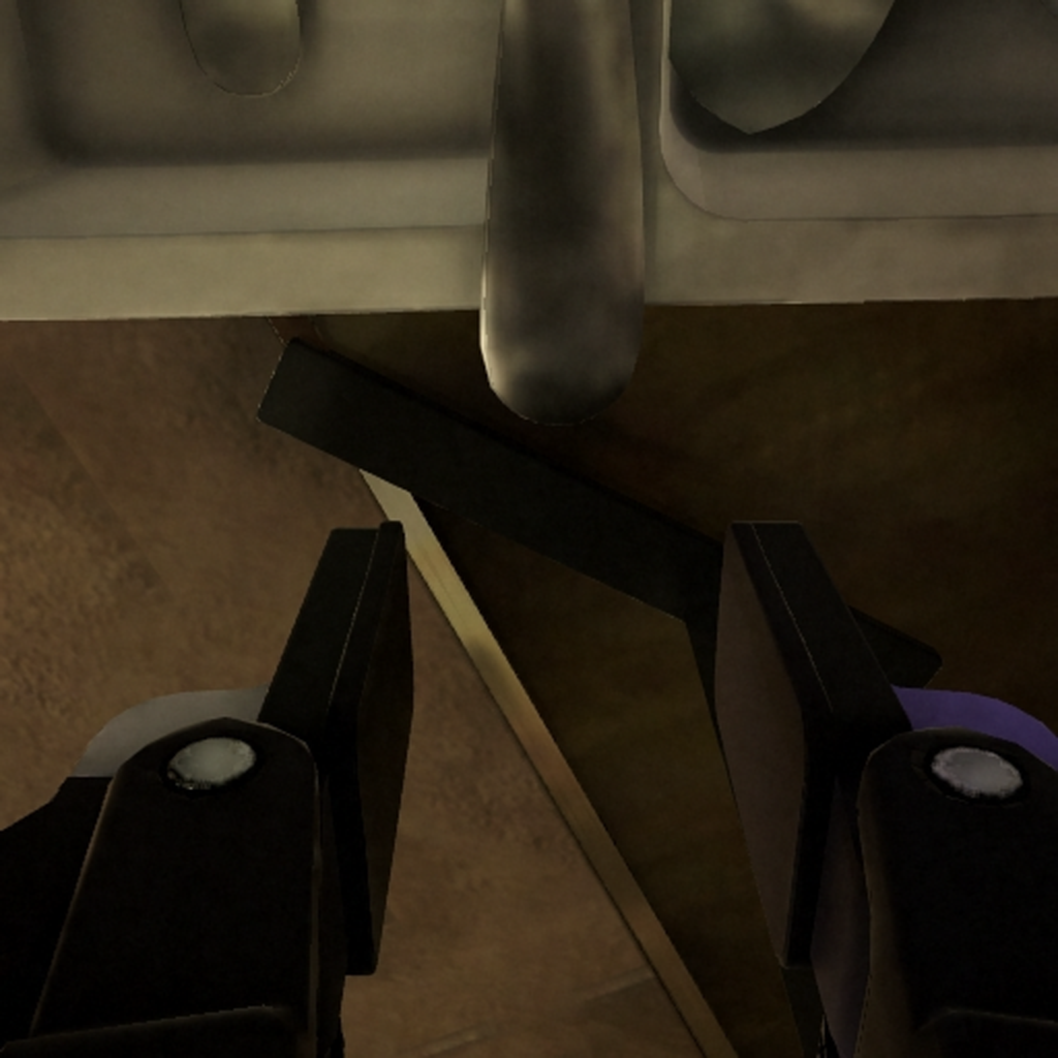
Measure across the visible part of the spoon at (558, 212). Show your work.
True size ~ 1.8 cm
Endpoints: (486, 212), (642, 212)
Apparent size = 642 - 486 = 156 px
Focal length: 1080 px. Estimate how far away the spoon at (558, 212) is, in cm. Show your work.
Depth = focal length * true size / apparent size = 1080 * 1.8 / 156 = 12.5 cm
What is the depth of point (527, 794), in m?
1.105
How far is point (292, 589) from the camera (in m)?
1.010
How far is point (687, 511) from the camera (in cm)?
98.4
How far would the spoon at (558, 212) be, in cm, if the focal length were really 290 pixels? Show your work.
Depth = focal length * true size / apparent size = 290 * 1.8 / 156 = 3.3 cm
